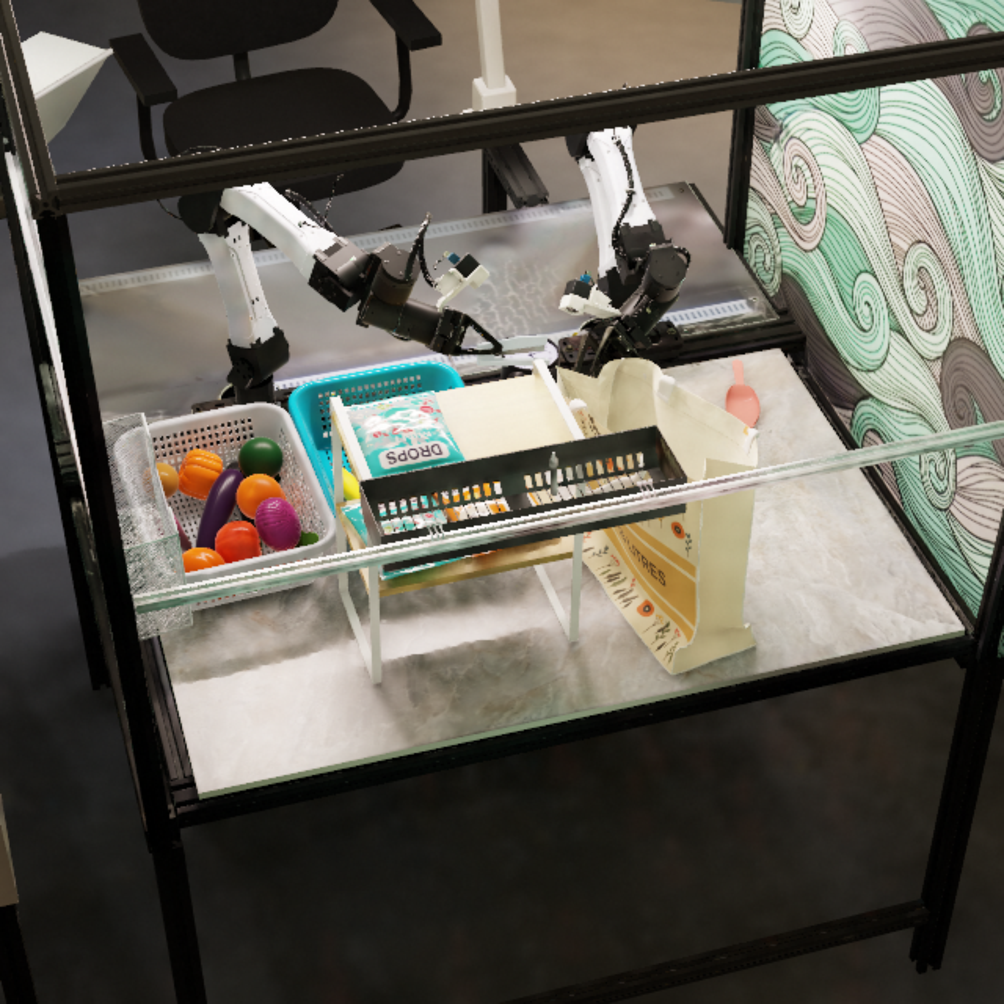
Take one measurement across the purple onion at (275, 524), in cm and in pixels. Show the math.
True size ≈ 6.2 cm
Opposite edges: (257, 531), (297, 517)
Apparent size = sqrt((297 - 257)^2 + (531 - 517)^2) = 42 px
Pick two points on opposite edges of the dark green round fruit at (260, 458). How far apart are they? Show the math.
True size ≈ 6.8 cm
Opposite edges: (238, 458), (283, 458)
Apparent size = 283 - 238 = 45 px
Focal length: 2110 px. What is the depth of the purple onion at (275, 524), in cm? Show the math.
Distance = focal length * true size / apparent size = 2110 * 6.2 / 42 = 311.5 cm
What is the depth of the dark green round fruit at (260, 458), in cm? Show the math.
Distance = focal length * true size / apparent size = 2110 * 6.8 / 45 = 318.8 cm
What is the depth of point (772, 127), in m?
3.486
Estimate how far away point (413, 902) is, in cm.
357.4
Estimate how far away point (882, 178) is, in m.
3.128
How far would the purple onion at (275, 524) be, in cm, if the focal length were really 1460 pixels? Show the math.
Distance = focal length * true size / apparent size = 1460 * 6.2 / 42 = 215.5 cm
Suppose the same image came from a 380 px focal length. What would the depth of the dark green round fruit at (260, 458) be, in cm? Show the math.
Distance = focal length * true size / apparent size = 380 * 6.8 / 45 = 57.4 cm
